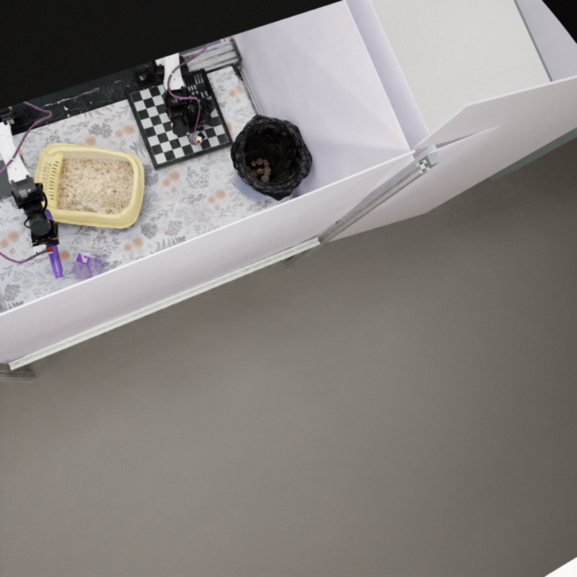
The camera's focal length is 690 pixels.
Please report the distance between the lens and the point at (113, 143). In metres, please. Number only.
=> 2.57
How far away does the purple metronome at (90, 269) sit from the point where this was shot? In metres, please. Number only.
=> 2.36
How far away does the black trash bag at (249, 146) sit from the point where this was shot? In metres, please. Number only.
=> 2.55
